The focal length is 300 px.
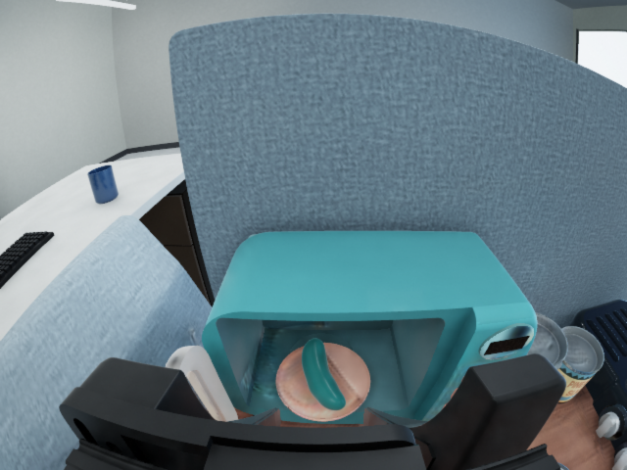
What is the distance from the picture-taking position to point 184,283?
343mm

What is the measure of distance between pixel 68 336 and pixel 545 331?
17.17 inches

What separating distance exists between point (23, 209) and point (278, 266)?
4.019ft

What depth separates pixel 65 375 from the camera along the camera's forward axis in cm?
16.4

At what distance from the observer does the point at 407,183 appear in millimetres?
215

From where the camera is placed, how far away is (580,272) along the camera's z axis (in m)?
0.255

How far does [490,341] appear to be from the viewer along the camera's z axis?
14.2 cm

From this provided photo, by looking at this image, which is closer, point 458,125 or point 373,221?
point 458,125

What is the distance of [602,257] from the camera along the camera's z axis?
0.797ft

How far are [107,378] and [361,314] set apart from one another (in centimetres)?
12.8

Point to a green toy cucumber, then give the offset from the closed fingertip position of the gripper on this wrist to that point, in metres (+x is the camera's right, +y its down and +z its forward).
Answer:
(314, 354), offset (-0.003, 0.004, 0.095)

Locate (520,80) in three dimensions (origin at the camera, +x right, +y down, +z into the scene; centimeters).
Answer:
(15.9, -11.8, 16.5)

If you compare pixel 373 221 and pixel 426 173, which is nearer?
pixel 426 173

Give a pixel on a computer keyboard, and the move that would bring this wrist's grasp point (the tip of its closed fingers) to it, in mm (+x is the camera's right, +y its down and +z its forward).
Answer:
(7, 269), offset (-668, -21, 252)

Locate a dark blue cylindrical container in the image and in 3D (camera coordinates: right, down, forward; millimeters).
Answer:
(98,177), at (-599, -160, 661)

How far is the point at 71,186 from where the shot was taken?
0.893m

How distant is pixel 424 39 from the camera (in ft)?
0.525

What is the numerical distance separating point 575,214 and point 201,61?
365 mm

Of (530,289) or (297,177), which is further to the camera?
(530,289)

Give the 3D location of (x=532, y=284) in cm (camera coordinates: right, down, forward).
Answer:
(24.5, 5.5, 26.4)
